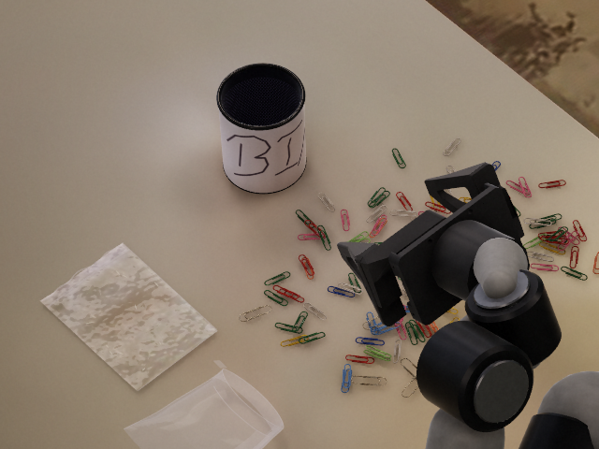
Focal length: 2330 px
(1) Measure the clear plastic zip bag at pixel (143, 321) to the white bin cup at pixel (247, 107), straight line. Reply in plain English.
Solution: They're about 0.25 m apart.
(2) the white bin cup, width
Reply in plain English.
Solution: Something like 0.08 m.
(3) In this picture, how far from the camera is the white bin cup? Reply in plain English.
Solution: Depth: 2.30 m.
